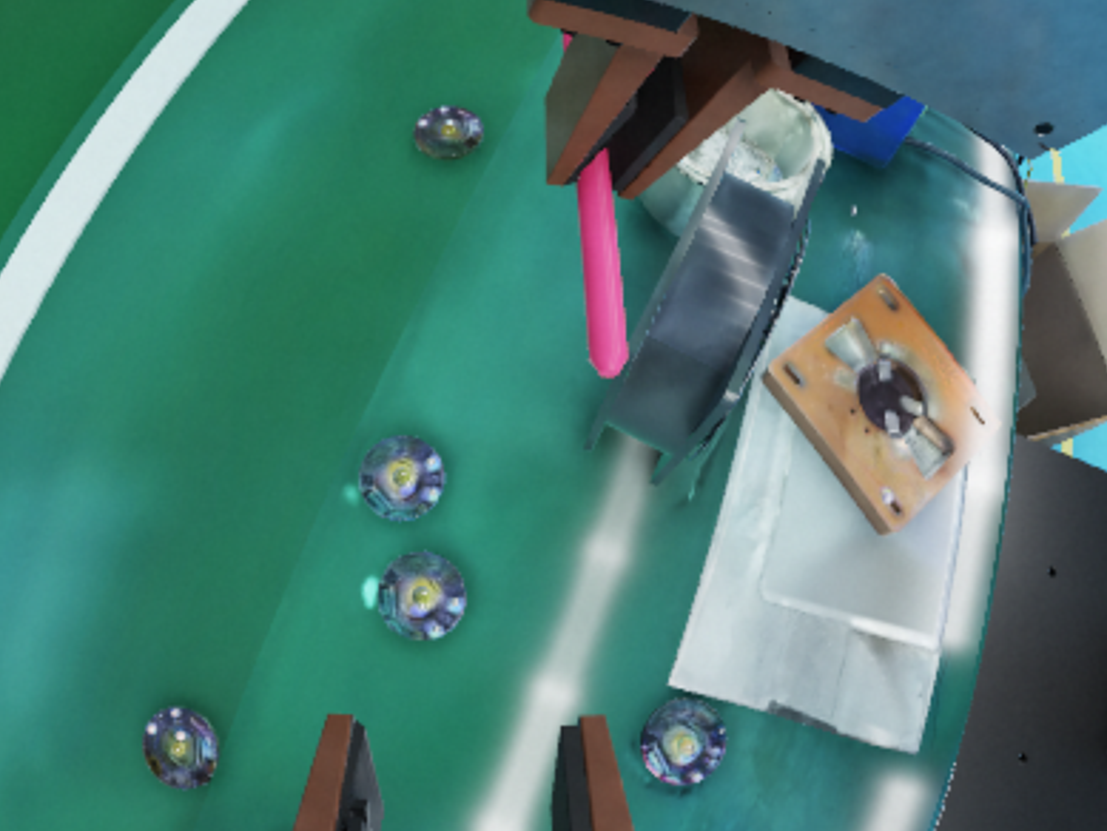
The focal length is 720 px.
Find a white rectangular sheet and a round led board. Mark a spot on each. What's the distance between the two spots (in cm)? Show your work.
White rectangular sheet: pixel (835, 636), depth ≈ 31.4 cm
Round led board: pixel (402, 468), depth ≈ 33.4 cm
Gap across the image ≈ 22.2 cm
Depth gap = 33.4 - 31.4 = 2.0 cm
Total distance = √(gap across the image² + depth gap²) = √(22.2² + 2.0²) = 22.3 cm
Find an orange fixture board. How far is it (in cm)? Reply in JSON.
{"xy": [872, 348], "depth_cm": 33.8}
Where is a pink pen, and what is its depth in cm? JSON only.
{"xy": [601, 237], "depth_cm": 15.3}
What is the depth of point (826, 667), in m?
0.31
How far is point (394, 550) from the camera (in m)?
0.33
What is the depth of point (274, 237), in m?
0.37
